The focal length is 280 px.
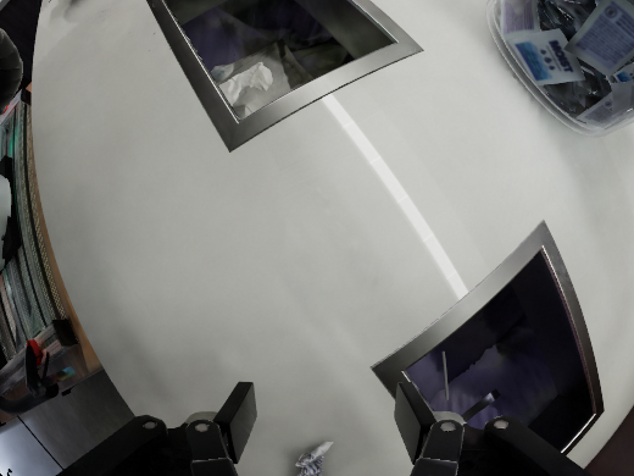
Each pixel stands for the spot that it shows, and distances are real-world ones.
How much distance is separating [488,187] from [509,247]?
5.0 cm

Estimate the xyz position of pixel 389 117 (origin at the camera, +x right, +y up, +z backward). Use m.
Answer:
(0.054, 0.089, -0.192)

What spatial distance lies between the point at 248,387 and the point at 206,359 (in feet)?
0.289

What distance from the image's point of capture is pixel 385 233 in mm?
186

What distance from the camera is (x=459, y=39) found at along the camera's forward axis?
198mm

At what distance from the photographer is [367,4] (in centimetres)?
19.9

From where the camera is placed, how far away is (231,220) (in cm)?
18.7

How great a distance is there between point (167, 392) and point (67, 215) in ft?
0.594

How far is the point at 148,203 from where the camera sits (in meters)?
0.189

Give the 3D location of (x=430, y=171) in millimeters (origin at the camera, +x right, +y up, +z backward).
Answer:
(83, 48, -189)

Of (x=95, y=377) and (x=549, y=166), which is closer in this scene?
(x=549, y=166)

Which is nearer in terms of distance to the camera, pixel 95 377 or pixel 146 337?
pixel 146 337

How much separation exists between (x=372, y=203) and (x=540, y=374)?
0.503 m

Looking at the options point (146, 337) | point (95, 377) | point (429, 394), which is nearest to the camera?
point (146, 337)

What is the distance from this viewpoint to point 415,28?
198mm

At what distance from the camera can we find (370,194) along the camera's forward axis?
0.188 meters

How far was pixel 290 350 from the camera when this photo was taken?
181 mm
